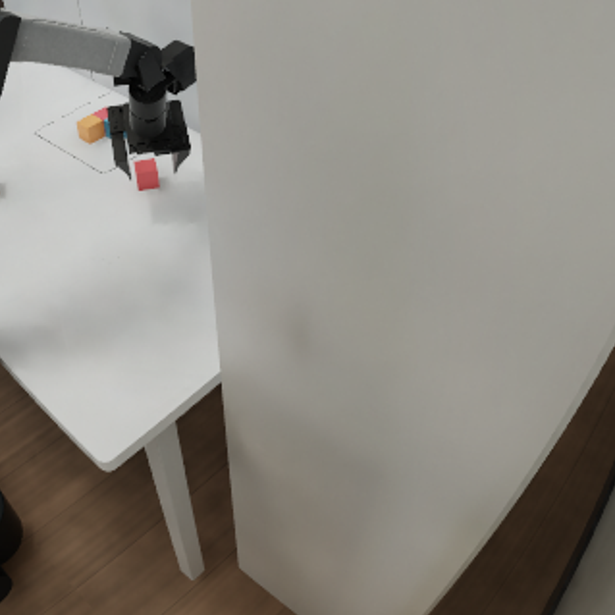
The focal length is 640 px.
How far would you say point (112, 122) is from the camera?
3.149ft

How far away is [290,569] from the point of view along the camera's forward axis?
1.153 m

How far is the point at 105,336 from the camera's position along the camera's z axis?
34.79 inches

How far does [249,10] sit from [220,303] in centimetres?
36.3

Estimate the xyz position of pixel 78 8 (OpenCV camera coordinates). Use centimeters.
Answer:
(-50.8, -65.8, 124.9)

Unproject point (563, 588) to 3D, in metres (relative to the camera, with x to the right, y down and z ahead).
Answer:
(0.587, 0.656, 1.305)

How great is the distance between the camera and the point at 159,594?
133.7cm

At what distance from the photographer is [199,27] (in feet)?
1.583

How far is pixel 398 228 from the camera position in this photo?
0.478m

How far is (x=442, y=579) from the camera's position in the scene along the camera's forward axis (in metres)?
0.776

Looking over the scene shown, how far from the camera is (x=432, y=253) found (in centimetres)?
47.0

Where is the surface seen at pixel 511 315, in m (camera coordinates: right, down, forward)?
(0.149, 0.009, 0.455)

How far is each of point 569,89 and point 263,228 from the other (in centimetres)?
32.8

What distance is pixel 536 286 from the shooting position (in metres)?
0.424
